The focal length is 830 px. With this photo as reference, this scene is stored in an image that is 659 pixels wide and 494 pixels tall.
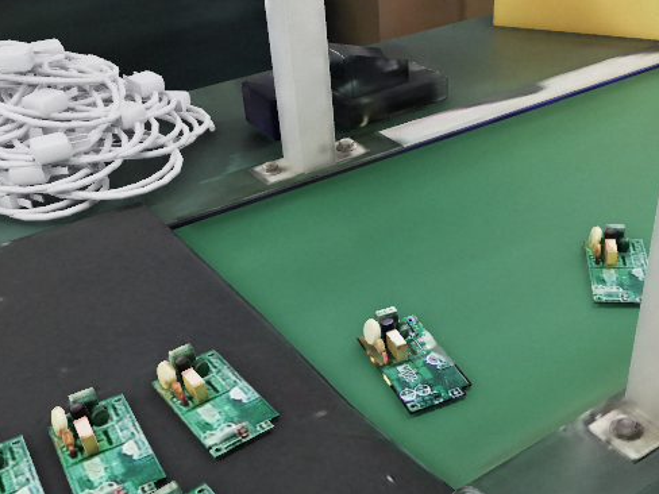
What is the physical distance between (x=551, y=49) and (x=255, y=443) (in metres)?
0.717

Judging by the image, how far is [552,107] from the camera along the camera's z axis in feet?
2.867

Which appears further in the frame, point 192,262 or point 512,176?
point 512,176

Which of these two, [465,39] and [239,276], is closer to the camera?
[239,276]

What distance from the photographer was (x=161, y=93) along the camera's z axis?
2.845 feet

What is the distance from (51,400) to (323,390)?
166 millimetres

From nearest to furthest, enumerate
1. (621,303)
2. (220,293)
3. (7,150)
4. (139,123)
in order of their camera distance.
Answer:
1. (621,303)
2. (220,293)
3. (7,150)
4. (139,123)

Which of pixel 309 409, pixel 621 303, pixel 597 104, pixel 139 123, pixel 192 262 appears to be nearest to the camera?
pixel 309 409

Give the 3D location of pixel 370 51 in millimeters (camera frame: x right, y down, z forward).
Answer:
(44, -204, 885)

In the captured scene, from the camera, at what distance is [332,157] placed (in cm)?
77.6

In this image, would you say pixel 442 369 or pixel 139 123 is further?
pixel 139 123

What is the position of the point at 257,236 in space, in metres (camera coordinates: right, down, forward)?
(-0.058, -0.008, 0.688)

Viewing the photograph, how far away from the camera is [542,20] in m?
1.072

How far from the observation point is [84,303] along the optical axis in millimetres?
610

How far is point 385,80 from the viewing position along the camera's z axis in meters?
0.856

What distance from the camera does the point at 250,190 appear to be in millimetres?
747

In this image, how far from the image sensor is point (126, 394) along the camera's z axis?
52.0 centimetres

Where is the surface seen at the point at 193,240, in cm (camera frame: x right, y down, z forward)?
(-10.9, -0.5, 69.0)

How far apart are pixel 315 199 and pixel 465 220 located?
13.6 centimetres

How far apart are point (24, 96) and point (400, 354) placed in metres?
0.421

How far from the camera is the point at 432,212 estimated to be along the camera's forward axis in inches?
27.60

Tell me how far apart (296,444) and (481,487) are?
10.7 centimetres

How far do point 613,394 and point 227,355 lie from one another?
0.245 metres
